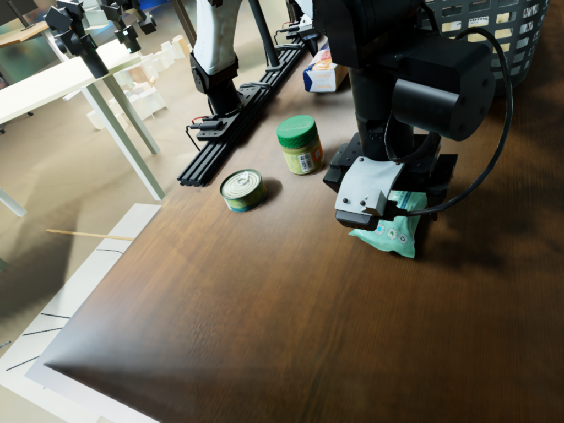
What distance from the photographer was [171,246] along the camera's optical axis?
1.910ft

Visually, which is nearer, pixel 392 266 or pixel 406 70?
pixel 406 70

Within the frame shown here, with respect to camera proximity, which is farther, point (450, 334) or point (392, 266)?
point (392, 266)

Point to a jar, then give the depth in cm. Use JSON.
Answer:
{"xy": [303, 162], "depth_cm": 58.5}

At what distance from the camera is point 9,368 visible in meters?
1.478

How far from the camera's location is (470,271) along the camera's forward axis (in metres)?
0.397

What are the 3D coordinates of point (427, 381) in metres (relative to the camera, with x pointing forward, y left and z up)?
(0.332, -0.138, -0.161)

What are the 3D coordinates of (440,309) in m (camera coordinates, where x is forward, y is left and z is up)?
(0.377, -0.171, -0.105)

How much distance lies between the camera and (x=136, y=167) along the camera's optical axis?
191.0cm

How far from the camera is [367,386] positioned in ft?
1.129

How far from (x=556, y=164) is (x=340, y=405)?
0.418m

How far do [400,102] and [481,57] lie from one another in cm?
6.5

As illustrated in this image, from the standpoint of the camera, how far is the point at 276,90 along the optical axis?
0.888 metres

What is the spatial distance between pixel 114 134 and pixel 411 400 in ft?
6.023

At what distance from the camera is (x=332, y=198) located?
549mm

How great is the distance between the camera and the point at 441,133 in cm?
28.5

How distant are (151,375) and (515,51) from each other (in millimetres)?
678
